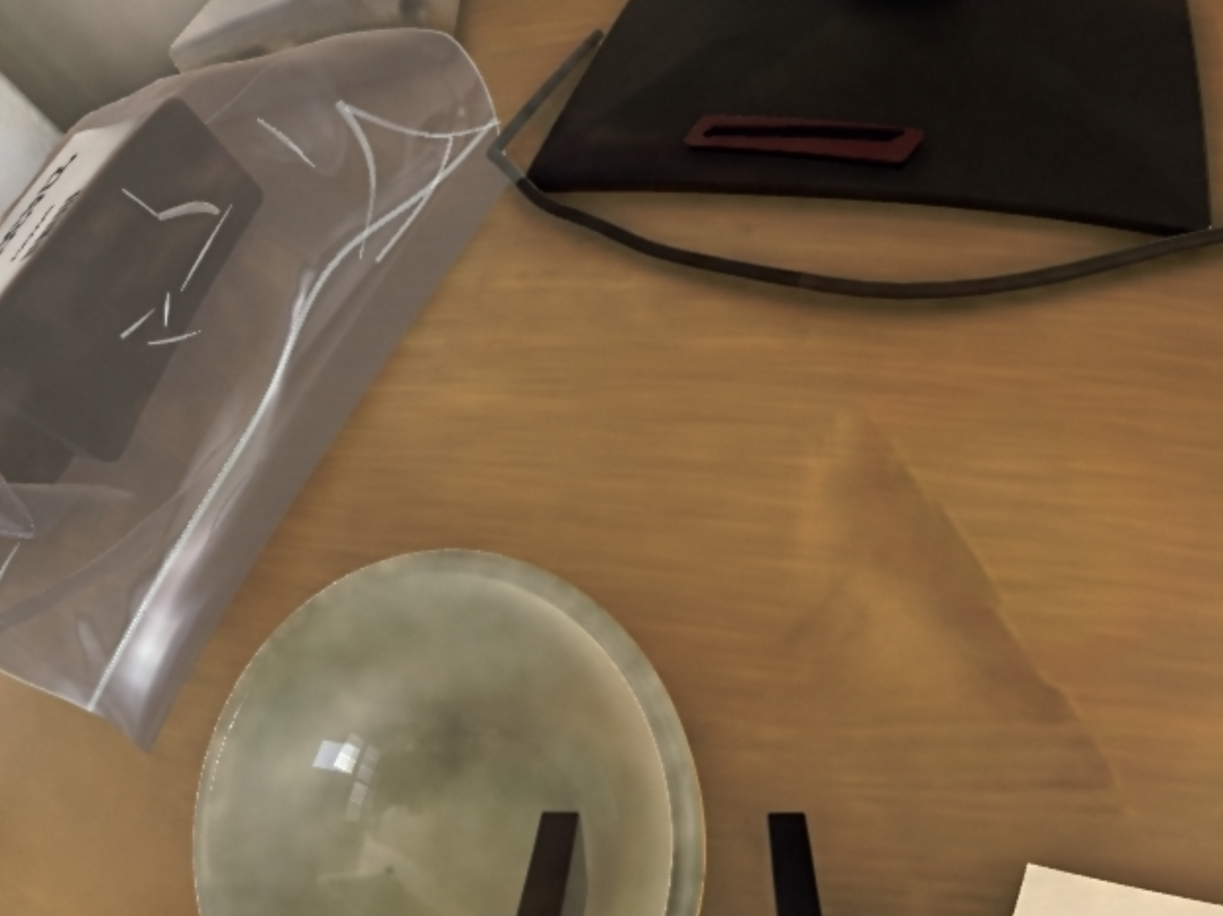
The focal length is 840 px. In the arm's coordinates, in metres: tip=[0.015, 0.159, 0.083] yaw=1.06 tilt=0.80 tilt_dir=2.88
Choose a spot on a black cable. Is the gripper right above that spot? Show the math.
Black cable: pixel (533, 197)
Spot straight below the gripper: (701, 853)
Offset right in the picture ≈ -0.071 m
Offset up in the picture ≈ 0.231 m
Picture right, in the arm's axes = (cos(yaw), sin(yaw)) = (cos(1.06), sin(1.06)) = (0.489, 0.872)
Picture up, in the arm's axes = (-sin(yaw), cos(yaw)) = (-0.872, 0.489)
Move = offset right × picture right + offset up × picture up = -0.071 × (0.489, 0.872) + 0.231 × (-0.872, 0.489) = (-0.236, 0.051) m
New position = tip + move = (0.015, 0.159) + (-0.236, 0.051) = (-0.221, 0.210) m
Length of the move = √((-0.236)² + 0.051²) = 0.241 m
Lined up (within 0.02 m)? 0.241 ≥ 0.02, so no
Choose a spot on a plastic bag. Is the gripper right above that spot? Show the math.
Plastic bag: pixel (164, 413)
Spot straight below the gripper: (701, 853)
Offset right in the picture ≈ -0.188 m
Offset up in the picture ≈ 0.134 m
Picture right, in the arm's axes = (cos(yaw), sin(yaw)) = (cos(1.06), sin(1.06)) = (0.489, 0.872)
Picture up, in the arm's axes = (-sin(yaw), cos(yaw)) = (-0.872, 0.489)
Move = offset right × picture right + offset up × picture up = -0.188 × (0.489, 0.872) + 0.134 × (-0.872, 0.489) = (-0.209, -0.098) m
New position = tip + move = (0.015, 0.159) + (-0.209, -0.098) = (-0.194, 0.061) m
Length of the move = √((-0.209)² + (-0.098)²) = 0.231 m
Lined up (within 0.02 m)? 0.231 ≥ 0.02, so no
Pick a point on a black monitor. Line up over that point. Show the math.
Black monitor: pixel (1056, 113)
Spot straight below the gripper: (701, 853)
Offset right in the picture ≈ 0.125 m
Offset up in the picture ≈ 0.236 m
Picture right, in the arm's axes = (cos(yaw), sin(yaw)) = (cos(1.06), sin(1.06)) = (0.489, 0.872)
Picture up, in the arm's axes = (-sin(yaw), cos(yaw)) = (-0.872, 0.489)
Move = offset right × picture right + offset up × picture up = 0.125 × (0.489, 0.872) + 0.236 × (-0.872, 0.489) = (-0.145, 0.224) m
New position = tip + move = (0.015, 0.159) + (-0.145, 0.224) = (-0.130, 0.383) m
Length of the move = √((-0.145)² + 0.224²) = 0.267 m
Lined up before moving (within 0.02 m)? 0.267 ≥ 0.02, so no
